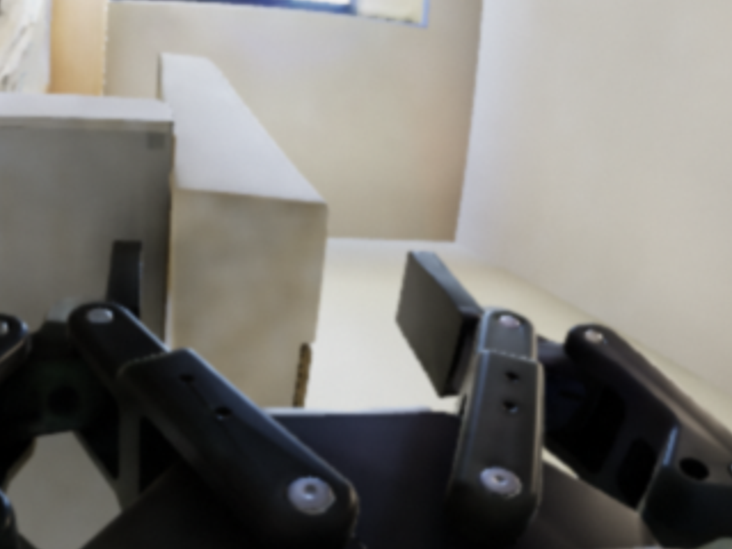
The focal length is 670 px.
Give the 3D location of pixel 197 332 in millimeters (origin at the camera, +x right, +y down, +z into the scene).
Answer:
(-45, 16, 174)

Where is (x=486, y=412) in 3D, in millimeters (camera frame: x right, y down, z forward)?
(18, 20, 97)

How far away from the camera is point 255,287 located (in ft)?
0.572

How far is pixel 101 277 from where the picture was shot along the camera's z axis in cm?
17.5

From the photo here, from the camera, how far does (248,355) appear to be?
0.182 m

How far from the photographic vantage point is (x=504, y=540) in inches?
3.13

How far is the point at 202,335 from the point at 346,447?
0.091 meters

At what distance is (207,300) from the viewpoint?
6.76 inches

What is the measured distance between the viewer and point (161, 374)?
3.58 inches

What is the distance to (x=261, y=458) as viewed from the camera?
7.9 centimetres

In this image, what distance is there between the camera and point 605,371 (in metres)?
0.128

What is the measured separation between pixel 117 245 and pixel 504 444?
0.330 ft

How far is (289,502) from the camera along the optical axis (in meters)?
0.073

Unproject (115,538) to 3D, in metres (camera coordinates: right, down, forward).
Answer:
(-0.028, 0.031, 0.069)
